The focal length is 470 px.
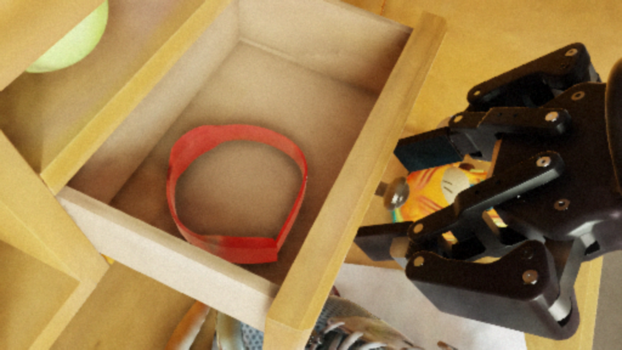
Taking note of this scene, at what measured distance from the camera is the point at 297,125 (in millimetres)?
320

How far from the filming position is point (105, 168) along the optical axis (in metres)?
0.256

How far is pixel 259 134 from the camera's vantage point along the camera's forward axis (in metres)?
0.301

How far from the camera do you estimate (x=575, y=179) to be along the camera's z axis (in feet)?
0.561

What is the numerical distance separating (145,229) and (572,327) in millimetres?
170

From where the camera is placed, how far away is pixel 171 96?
293 millimetres

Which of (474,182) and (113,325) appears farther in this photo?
(474,182)

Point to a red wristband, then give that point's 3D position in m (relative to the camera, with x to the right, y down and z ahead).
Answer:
(216, 246), at (-0.050, 0.038, 0.248)

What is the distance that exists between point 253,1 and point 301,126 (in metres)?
0.092

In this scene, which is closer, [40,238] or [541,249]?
[541,249]

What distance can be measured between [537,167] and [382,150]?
0.073m

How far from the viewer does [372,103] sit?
33.8 cm

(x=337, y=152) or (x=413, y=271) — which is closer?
(x=413, y=271)

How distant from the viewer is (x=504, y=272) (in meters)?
0.161

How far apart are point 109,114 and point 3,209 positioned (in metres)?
0.061

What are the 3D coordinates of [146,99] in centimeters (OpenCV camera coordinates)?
(-9.4, -4.3, 26.6)

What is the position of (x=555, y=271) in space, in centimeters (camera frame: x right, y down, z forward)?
(8.2, 3.2, 15.7)

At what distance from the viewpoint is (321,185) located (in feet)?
0.977
